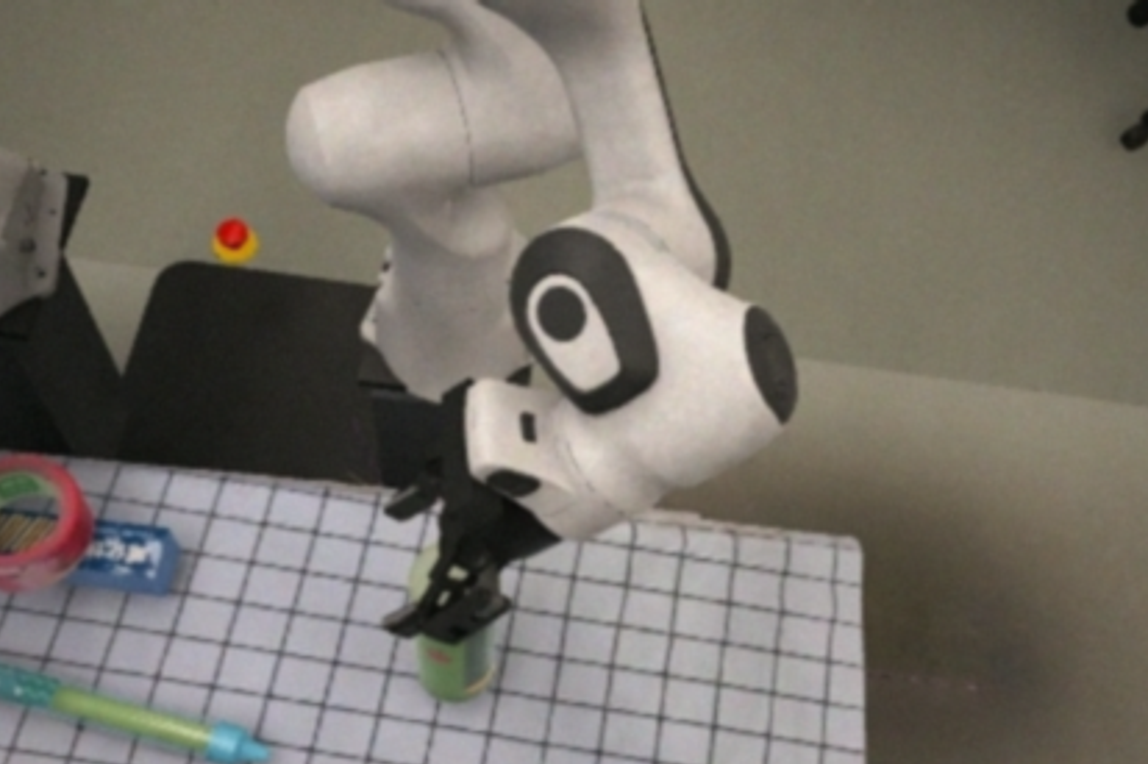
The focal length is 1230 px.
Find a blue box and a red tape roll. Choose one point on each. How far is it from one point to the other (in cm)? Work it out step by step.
Blue box: pixel (151, 548), depth ≈ 107.5 cm
Red tape roll: pixel (62, 557), depth ≈ 103.3 cm
Offset across the image ≈ 5.9 cm
Depth offset = 107.5 - 103.3 = 4.2 cm
Total distance = √(offset across the image² + depth offset²) = √(5.9² + 4.2²) = 7.2 cm
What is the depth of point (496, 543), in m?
0.798
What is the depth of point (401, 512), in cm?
90.7
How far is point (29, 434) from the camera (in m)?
1.396
